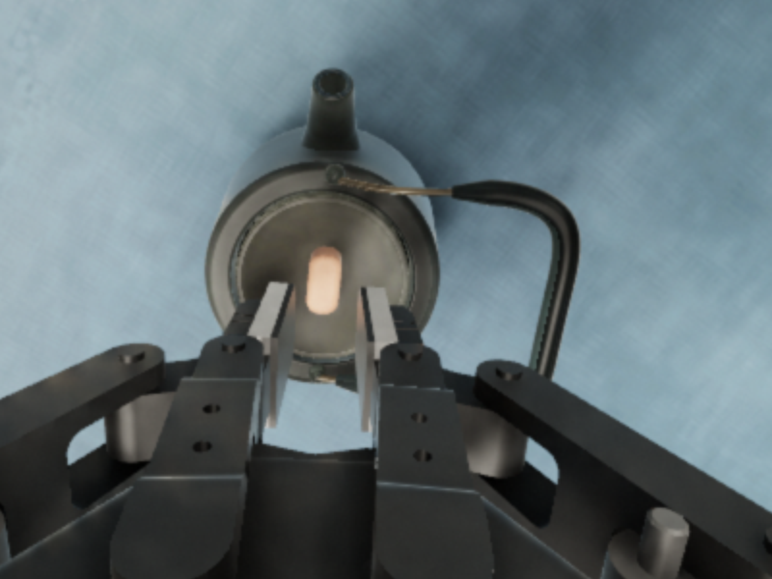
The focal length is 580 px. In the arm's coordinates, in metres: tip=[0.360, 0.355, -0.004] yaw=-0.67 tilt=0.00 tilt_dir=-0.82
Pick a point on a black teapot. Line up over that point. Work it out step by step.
Black teapot: at (336, 165)
Where the gripper would land: (328, 283)
Offset right in the picture ≈ 0.001 m
Offset up in the picture ≈ 0.039 m
Picture right, in the arm's axes = (cos(yaw), sin(yaw)) = (cos(-0.67), sin(-0.67)) = (0.784, -0.621)
Picture up, in the arm's axes = (-sin(yaw), cos(yaw)) = (0.621, 0.784)
Move = offset right × picture right + offset up × picture up = 0.001 × (0.784, -0.621) + 0.039 × (0.621, 0.784) = (0.025, 0.030) m
Target = tip + move = (0.360, 0.355) + (0.025, 0.030) = (0.385, 0.385) m
Length of the move = √(0.025² + 0.030²) = 0.039 m
Lined up already (within 0.02 m)? 0.039 ≥ 0.02, so no
